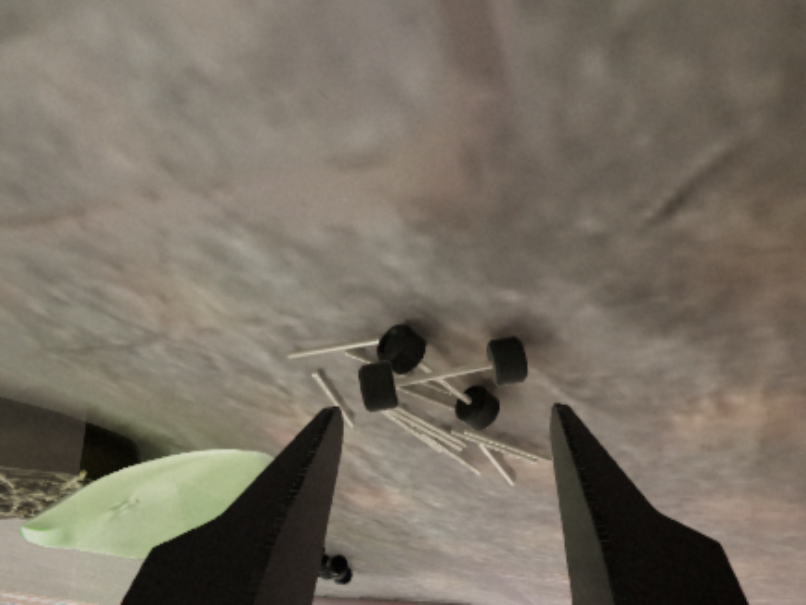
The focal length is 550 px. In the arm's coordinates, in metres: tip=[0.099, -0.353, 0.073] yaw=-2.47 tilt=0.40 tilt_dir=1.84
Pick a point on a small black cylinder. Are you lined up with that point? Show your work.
Small black cylinder: pixel (504, 368)
Spot straight below the gripper: (465, 328)
Offset right in the picture: about 0.008 m
Offset up in the picture: about 0.001 m
Picture right, in the arm's axes = (cos(yaw), sin(yaw)) = (cos(-2.47), sin(-2.47)) = (-0.783, -0.622)
Picture up, in the arm's axes = (-sin(yaw), cos(yaw)) = (0.622, -0.783)
Move = offset right * picture right + offset up * picture up = 0.008 * (-0.783, -0.622) + 0.001 * (0.622, -0.783) = (-0.006, -0.006) m
Goal = tip + move = (0.099, -0.353) + (-0.006, -0.006) = (0.093, -0.359) m
Length of the move = sqrt((-0.006)^2 + (-0.006)^2) = 0.008 m
Lined up (within 0.02 m)? 0.008 < 0.02, so yes
